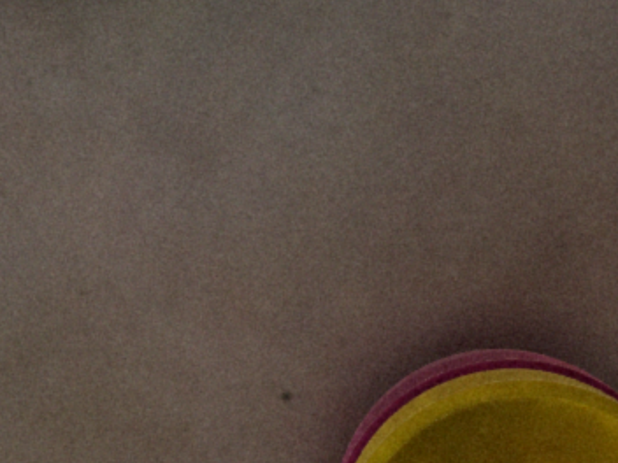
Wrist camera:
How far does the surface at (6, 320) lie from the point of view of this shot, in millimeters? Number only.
246
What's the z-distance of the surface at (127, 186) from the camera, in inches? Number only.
9.5
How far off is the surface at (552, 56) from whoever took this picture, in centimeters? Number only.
24.1
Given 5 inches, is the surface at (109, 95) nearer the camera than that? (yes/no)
no
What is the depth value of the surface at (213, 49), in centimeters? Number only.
23.9
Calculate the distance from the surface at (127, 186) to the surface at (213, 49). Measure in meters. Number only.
0.030
